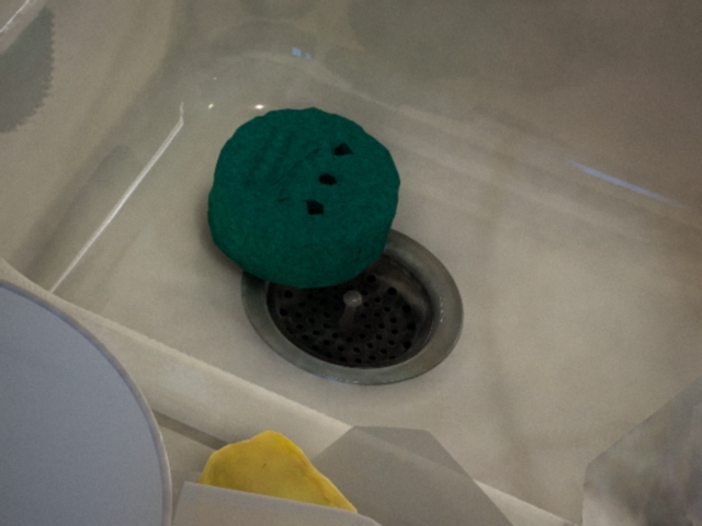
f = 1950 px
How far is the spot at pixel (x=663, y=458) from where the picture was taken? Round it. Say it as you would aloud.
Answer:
Sixty-eight centimetres.
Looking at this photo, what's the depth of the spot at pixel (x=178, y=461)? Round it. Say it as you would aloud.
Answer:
Sixty-seven centimetres.
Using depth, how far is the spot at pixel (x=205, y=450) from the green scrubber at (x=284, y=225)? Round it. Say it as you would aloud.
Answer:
Thirty-one centimetres.
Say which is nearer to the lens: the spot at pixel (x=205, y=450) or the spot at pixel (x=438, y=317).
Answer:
The spot at pixel (x=205, y=450).
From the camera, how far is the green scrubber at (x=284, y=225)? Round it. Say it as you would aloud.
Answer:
Ninety-eight centimetres.
